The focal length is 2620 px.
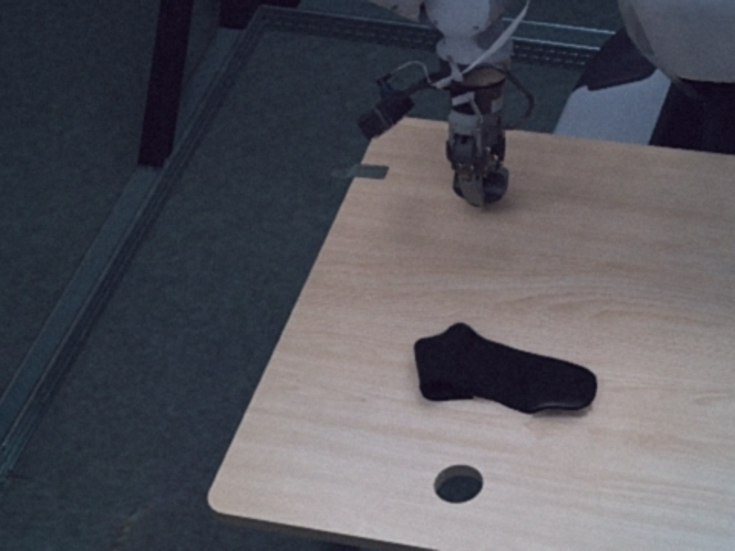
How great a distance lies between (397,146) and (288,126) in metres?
1.046

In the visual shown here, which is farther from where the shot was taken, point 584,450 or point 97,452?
point 97,452

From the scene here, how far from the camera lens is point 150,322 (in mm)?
3762

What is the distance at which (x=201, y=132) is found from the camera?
13.151ft

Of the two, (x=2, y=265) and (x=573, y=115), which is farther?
(x=2, y=265)

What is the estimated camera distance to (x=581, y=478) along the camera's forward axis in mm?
2602

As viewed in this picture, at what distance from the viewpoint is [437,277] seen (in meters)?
2.826

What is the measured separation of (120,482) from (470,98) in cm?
102.2

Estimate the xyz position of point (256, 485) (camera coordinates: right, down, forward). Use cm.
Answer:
(-11.3, 21.4, 265.7)

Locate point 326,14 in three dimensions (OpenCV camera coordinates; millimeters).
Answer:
(-64, -410, 4108)

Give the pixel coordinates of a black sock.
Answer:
[481,369]

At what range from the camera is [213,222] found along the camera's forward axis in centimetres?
388.8

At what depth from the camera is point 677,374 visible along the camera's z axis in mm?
2679

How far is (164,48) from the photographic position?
12.846ft

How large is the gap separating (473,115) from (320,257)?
241mm

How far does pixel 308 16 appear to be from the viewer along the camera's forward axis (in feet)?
13.535

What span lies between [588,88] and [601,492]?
3.207 feet

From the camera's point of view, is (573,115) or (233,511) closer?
(233,511)
